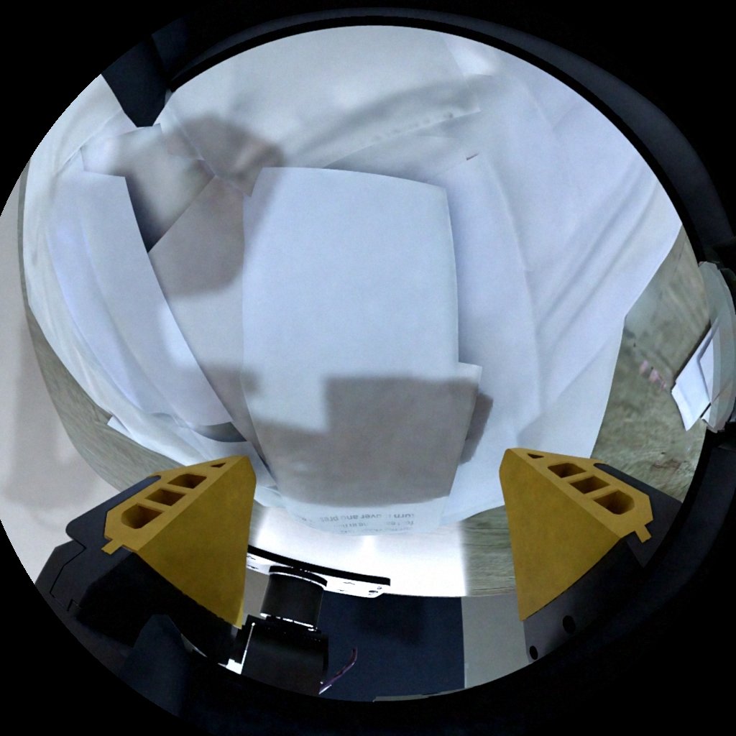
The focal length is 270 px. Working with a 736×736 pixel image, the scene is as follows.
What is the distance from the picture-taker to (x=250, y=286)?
0.204ft

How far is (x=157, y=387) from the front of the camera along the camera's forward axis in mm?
85

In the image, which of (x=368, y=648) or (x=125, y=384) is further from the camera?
(x=368, y=648)

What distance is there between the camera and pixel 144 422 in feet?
0.380

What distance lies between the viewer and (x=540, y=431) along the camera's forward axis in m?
0.114

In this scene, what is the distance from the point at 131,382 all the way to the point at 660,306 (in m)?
0.255

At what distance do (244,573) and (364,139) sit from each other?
132 mm

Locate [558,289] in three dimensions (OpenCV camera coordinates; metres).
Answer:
(0.064, -0.026, 0.074)

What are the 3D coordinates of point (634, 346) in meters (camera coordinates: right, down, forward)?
(0.134, -0.011, 0.091)

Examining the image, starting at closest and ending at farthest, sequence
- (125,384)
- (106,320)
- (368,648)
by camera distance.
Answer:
1. (106,320)
2. (125,384)
3. (368,648)

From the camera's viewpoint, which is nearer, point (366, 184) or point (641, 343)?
point (366, 184)

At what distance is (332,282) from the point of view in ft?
0.196

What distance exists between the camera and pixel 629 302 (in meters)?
0.079

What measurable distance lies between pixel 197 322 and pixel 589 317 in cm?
13.8

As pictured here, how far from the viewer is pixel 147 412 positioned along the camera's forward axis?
4.08 inches

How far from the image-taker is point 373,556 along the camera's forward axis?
0.206m

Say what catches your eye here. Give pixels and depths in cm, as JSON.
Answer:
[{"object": "white paper sheet", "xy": [392, 397], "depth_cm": 7.5}]

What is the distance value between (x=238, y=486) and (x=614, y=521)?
0.353 feet
